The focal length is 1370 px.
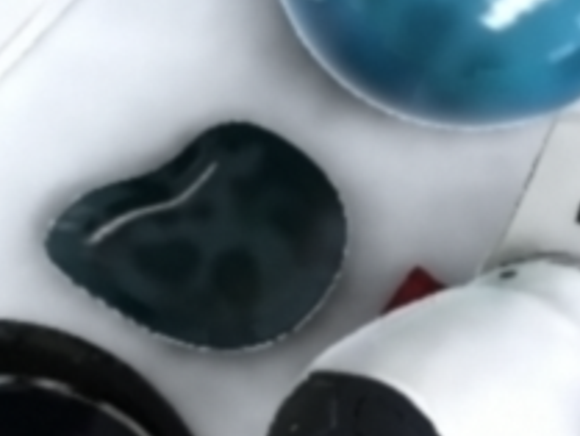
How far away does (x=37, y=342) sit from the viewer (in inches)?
27.25

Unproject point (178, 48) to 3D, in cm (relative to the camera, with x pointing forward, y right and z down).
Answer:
(72.8, -5.9, -8.9)

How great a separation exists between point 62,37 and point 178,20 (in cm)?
6.2

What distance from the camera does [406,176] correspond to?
723mm

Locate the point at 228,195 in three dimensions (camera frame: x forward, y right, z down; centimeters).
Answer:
(70.9, -3.2, -1.1)

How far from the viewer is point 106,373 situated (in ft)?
2.269

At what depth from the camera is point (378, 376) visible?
14.21 inches

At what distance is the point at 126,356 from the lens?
697 mm

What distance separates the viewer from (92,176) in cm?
71.3

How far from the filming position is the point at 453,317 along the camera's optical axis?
392 millimetres

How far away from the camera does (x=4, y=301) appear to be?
2.290 feet

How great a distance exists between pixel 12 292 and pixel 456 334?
0.369 m

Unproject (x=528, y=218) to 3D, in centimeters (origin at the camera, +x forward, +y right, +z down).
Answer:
(47.9, 8.2, 0.0)

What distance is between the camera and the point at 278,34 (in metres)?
0.732
